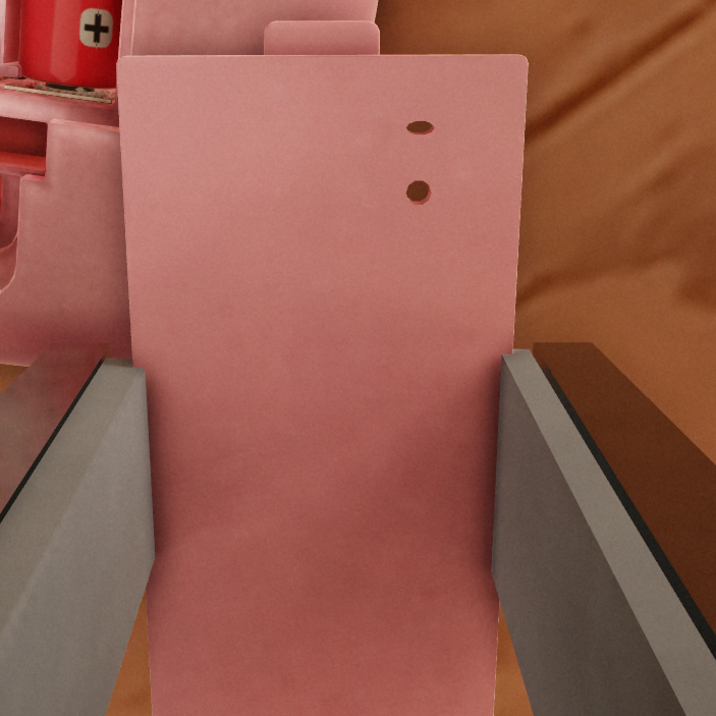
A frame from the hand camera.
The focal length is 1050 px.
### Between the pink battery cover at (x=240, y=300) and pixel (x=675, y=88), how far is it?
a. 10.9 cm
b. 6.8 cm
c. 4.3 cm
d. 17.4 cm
b

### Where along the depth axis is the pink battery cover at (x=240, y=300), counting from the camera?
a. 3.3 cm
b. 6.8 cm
b

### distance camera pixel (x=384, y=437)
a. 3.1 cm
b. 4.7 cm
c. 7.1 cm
c

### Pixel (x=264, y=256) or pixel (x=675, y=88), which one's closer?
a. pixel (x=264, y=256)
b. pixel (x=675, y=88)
a

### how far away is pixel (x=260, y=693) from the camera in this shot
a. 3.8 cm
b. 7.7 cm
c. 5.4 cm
b

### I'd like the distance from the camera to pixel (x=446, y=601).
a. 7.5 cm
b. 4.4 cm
a

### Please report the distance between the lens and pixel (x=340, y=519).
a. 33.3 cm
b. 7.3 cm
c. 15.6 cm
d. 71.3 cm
b

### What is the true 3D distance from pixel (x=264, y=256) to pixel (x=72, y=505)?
2.3 cm

